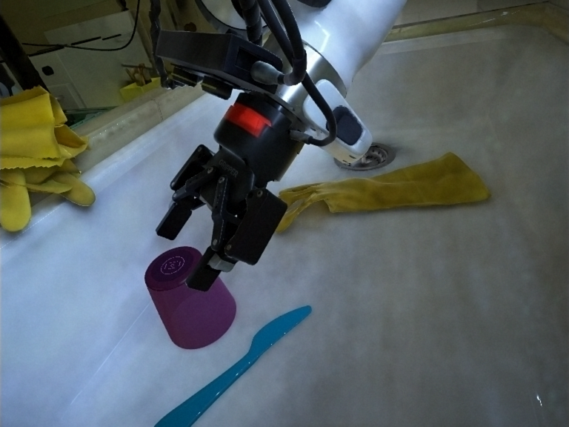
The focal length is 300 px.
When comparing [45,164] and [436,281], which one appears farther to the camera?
[436,281]

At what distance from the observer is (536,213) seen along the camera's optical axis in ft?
1.02

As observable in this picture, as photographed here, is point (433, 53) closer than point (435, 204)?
No

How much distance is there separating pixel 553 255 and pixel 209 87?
32.1 centimetres

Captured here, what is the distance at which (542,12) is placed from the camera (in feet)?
1.50

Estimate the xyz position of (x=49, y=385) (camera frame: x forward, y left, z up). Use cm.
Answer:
(26.5, 20.5, -15.0)

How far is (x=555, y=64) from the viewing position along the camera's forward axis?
37.2cm

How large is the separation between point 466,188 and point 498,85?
236 mm

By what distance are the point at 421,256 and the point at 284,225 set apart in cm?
17.6

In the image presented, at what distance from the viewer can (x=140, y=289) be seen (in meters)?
0.35

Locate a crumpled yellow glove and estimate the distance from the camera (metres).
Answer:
[22, 153], 0.250 metres

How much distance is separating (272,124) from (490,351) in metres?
0.26

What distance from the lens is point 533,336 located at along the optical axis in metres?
0.25

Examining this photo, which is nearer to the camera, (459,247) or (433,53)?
(459,247)

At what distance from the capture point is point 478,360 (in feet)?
0.82

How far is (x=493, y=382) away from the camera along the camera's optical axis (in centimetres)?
23.5

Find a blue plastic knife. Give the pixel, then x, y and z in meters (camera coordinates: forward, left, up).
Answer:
(276, 330), at (0.302, 0.008, -0.116)

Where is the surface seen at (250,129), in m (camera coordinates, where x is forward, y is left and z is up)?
(0.248, 0.028, 0.069)

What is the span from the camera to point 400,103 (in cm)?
60.9
